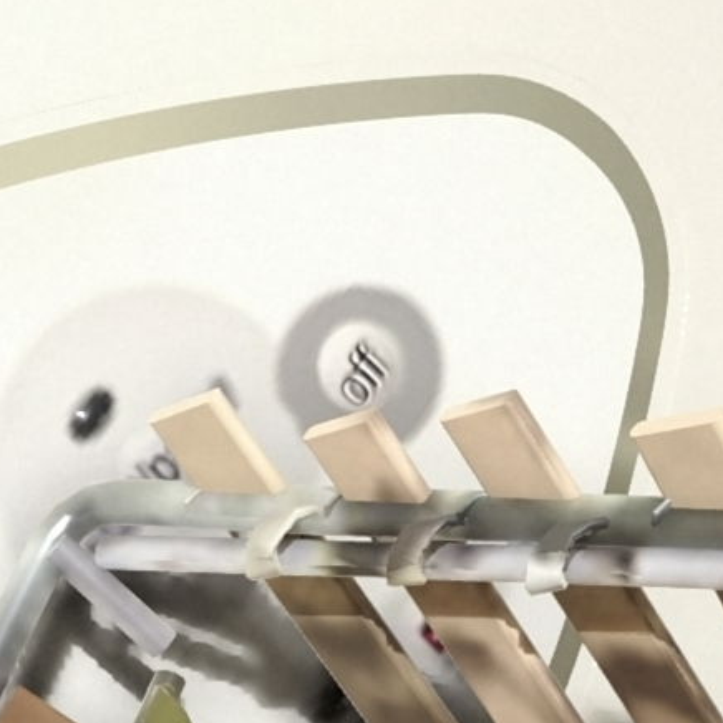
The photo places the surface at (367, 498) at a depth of 32.8 cm.
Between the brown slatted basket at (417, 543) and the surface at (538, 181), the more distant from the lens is the surface at (538, 181).
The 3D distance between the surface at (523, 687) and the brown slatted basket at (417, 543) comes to 2.4 cm.
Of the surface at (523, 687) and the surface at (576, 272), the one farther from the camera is the surface at (576, 272).
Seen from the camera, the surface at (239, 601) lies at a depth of 38.1 cm.
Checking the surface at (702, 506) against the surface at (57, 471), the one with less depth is the surface at (702, 506).
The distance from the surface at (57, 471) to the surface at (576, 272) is 6.2 cm.
